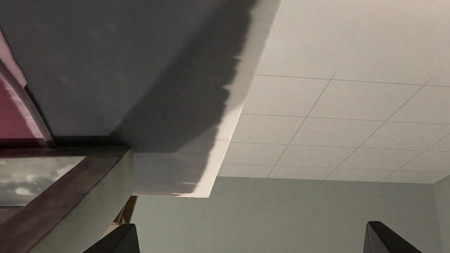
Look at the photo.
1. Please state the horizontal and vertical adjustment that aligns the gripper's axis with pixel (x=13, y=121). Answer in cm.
left by 17.4 centimeters and down by 9.1 centimeters
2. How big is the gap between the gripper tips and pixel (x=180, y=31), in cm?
16.4 centimeters
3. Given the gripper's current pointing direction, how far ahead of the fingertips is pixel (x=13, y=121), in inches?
9.1 inches
